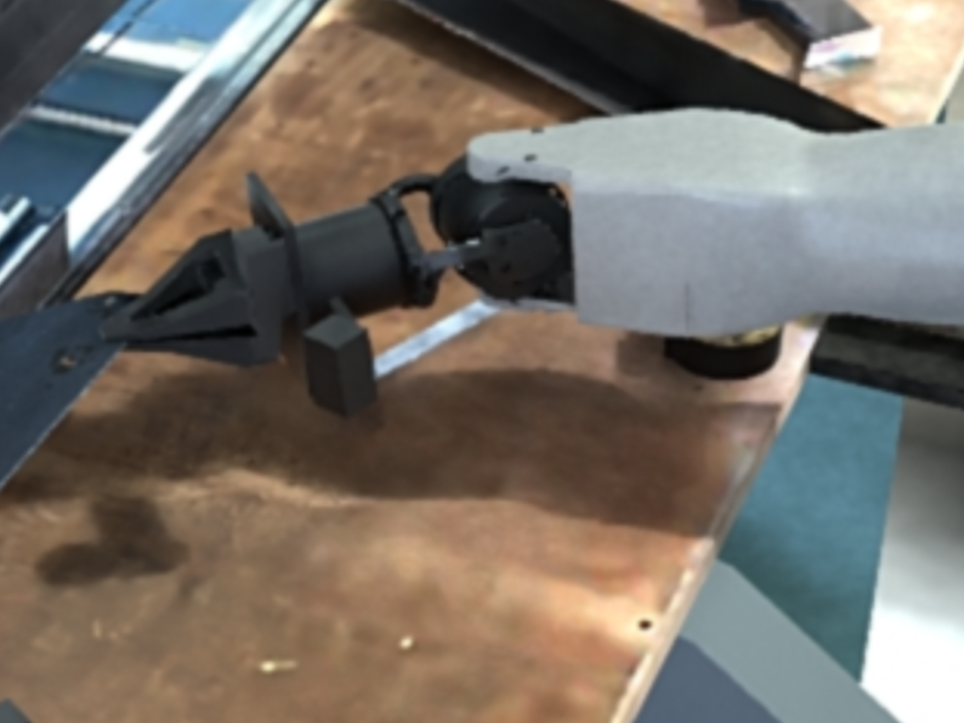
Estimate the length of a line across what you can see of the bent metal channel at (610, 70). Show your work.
True span ≈ 6.8 cm
Edge pixels: (594, 107), (639, 9)
Apparent span = √((639 − 594)² + (107 − 9)²) = 108 px
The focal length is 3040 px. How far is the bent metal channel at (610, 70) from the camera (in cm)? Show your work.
Distance from the camera = focal length × true span / apparent span = 3040 × 6.8 / 108 = 191.4 cm
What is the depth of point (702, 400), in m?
1.65
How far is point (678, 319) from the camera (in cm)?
156.8
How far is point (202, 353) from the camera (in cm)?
155.6
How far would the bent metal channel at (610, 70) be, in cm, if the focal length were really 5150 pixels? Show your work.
Distance from the camera = focal length × true span / apparent span = 5150 × 6.8 / 108 = 324.3 cm
